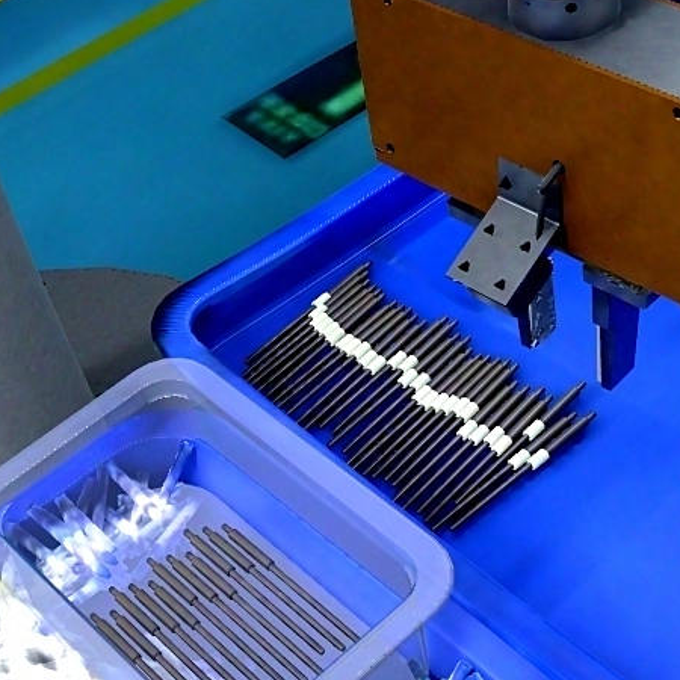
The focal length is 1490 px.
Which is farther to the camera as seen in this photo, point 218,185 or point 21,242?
point 218,185

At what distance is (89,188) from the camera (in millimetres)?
2113

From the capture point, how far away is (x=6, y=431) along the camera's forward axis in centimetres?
112.2

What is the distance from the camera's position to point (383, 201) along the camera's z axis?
0.755 meters

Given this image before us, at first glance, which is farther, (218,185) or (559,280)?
(218,185)

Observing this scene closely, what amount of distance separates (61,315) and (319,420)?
79.0 cm

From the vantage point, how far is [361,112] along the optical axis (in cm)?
214.9

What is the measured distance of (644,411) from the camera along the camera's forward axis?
0.667 metres

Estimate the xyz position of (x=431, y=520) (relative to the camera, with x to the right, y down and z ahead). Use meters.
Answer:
(0.039, 0.077, 0.634)

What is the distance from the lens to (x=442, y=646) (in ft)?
1.834

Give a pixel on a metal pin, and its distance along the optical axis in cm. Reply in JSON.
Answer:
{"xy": [148, 646], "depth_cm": 59.8}

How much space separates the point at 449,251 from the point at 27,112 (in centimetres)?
162.4

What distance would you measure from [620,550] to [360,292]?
19.8 cm

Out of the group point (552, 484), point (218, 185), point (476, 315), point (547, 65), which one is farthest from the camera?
point (218, 185)

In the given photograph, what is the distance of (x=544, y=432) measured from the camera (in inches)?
25.82

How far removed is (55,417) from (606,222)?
73.4 cm

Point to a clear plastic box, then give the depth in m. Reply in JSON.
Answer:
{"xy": [168, 392], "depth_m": 0.628}

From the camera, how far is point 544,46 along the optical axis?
0.468 meters

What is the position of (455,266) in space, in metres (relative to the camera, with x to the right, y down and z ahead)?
(0.041, -0.026, 0.521)
